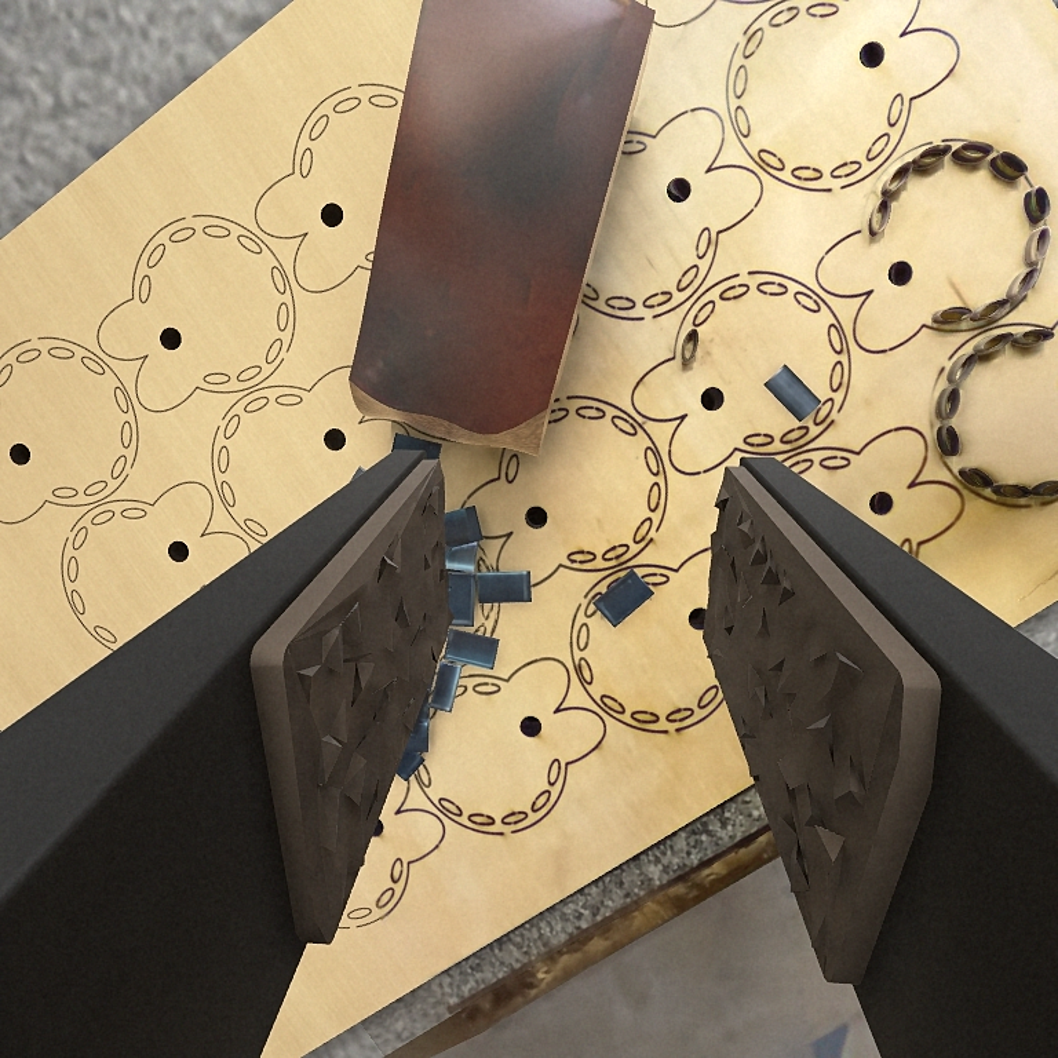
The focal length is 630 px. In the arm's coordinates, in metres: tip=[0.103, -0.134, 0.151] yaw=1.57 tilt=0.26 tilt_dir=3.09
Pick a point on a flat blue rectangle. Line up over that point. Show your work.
Flat blue rectangle: at (624, 599)
Where the gripper would land: (568, 489)
Gap right in the picture ≈ 0.028 m
Gap up in the picture ≈ -0.051 m
Picture right, in the arm's axes = (cos(yaw), sin(yaw)) = (cos(1.57), sin(1.57)) = (0.001, 1.000)
Picture up, in the arm's axes = (-sin(yaw), cos(yaw)) = (-1.000, 0.001)
Move = gap right × picture right + gap up × picture up = 0.028 × (0.001, 1.000) + (-0.051) × (-1.000, 0.001) = (0.051, 0.028) m
Goal = tip + move = (0.103, -0.134) + (0.051, 0.028) = (0.154, -0.106) m
Distance to move = √(0.051² + 0.028²) = 0.058 m
Lined up before the move (within 0.02 m)? 0.058 ≥ 0.02, so no
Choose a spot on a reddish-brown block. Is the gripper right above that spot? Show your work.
Reddish-brown block: at (477, 273)
Where the gripper would land: (568, 489)
Gap right in the picture ≈ -0.034 m
Gap up in the picture ≈ 0.077 m
Picture right, in the arm's axes = (cos(yaw), sin(yaw)) = (cos(1.57), sin(1.57)) = (0.001, 1.000)
Picture up, in the arm's axes = (-sin(yaw), cos(yaw)) = (-1.000, 0.001)
Move = gap right × picture right + gap up × picture up = -0.034 × (0.001, 1.000) + 0.077 × (-1.000, 0.001) = (-0.077, -0.034) m
Goal = tip + move = (0.103, -0.134) + (-0.077, -0.034) = (0.026, -0.168) m
Distance to move = √((-0.077)² + (-0.034)²) = 0.084 m
Lined up (within 0.02 m)? 0.084 ≥ 0.02, so no
